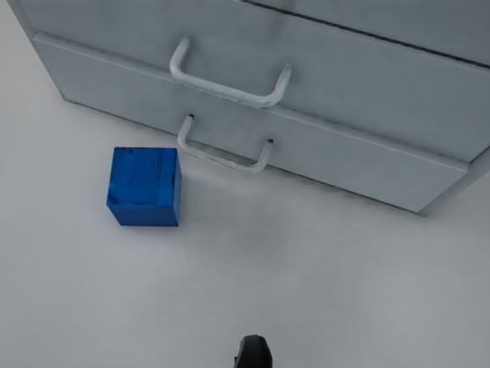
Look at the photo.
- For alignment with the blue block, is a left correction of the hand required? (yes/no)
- Yes.
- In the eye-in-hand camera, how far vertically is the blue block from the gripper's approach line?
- Up 10 mm.
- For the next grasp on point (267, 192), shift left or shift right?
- Left.
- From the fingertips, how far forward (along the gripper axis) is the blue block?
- Around 199 mm.
